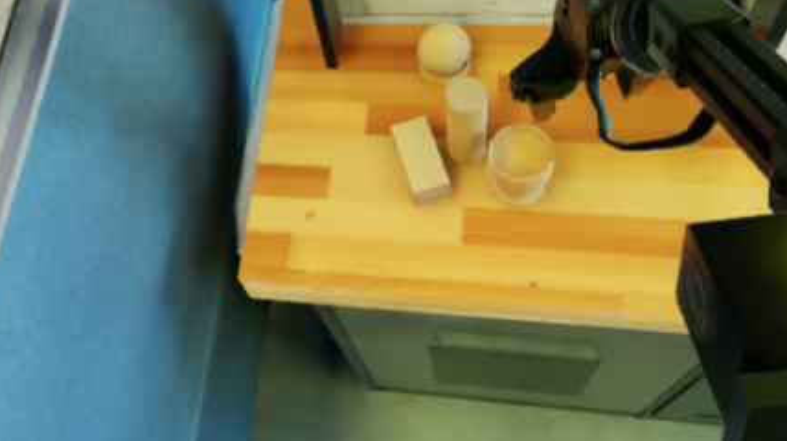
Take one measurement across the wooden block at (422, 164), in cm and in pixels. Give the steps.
Real size ~ 6.6 cm
Edge pixels: (408, 121), (434, 201)
Apparent size = sqrt((434 - 408)**2 + (201 - 121)**2) = 84 px
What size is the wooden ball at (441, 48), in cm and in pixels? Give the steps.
Real size ~ 4.2 cm
Edge pixels: (417, 48), (470, 48)
Apparent size = 470 - 417 = 53 px
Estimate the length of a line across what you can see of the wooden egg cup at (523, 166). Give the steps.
Real size ~ 4.6 cm
Edge pixels: (487, 166), (553, 166)
Apparent size = 553 - 487 = 66 px
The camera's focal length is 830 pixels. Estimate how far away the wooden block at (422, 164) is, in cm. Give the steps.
Distance from the camera = focal length * real size / apparent size = 830 * 6.6 / 84 = 65.2 cm
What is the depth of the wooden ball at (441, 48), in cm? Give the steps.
Distance from the camera = focal length * real size / apparent size = 830 * 4.2 / 53 = 65.8 cm
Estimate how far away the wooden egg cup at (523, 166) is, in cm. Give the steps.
Distance from the camera = focal length * real size / apparent size = 830 * 4.6 / 66 = 57.8 cm
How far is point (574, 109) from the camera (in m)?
0.667
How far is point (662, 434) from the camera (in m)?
1.043
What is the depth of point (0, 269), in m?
0.498
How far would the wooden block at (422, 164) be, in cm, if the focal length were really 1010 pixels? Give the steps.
Distance from the camera = focal length * real size / apparent size = 1010 * 6.6 / 84 = 79.4 cm
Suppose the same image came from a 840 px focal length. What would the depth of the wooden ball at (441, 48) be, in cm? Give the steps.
Distance from the camera = focal length * real size / apparent size = 840 * 4.2 / 53 = 66.6 cm
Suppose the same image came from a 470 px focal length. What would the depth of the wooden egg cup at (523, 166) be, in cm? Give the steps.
Distance from the camera = focal length * real size / apparent size = 470 * 4.6 / 66 = 32.8 cm
